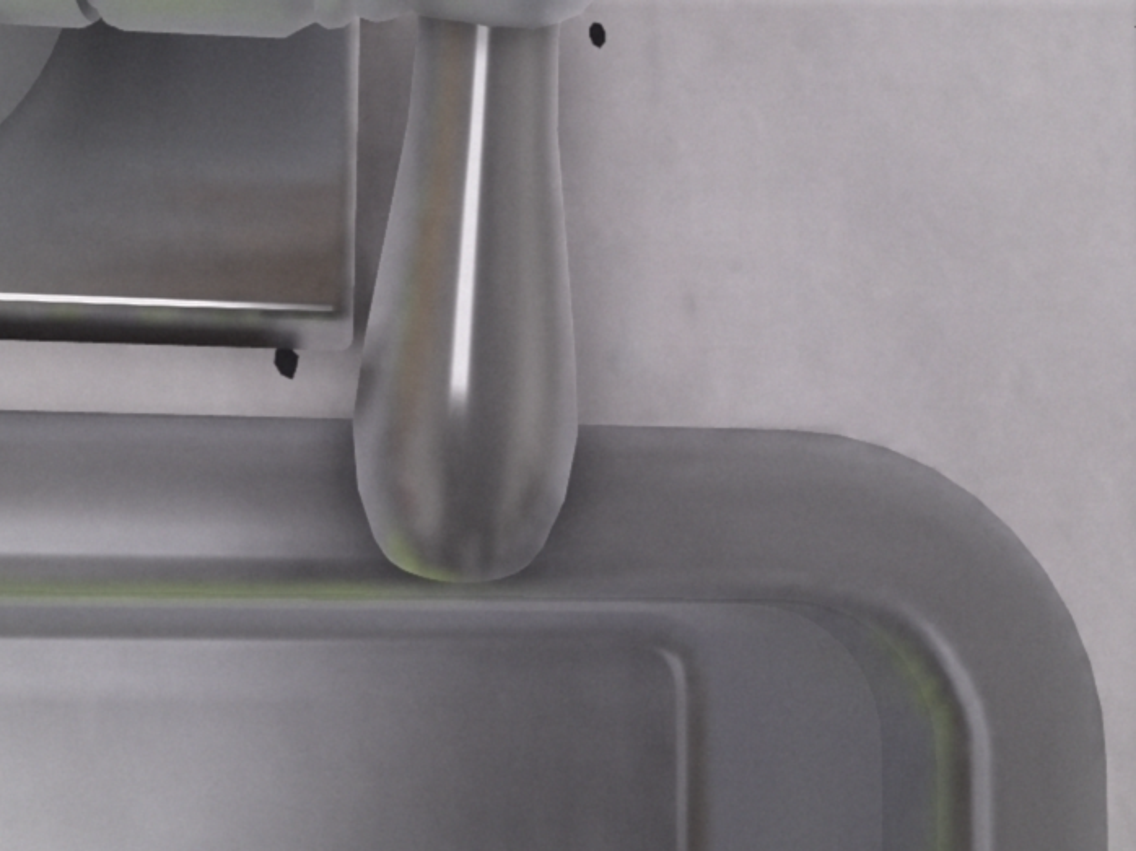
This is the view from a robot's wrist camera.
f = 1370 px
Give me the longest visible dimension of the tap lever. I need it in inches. 1.5 inches
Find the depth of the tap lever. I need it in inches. 3.7 inches
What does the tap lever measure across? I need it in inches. 0.5 inches
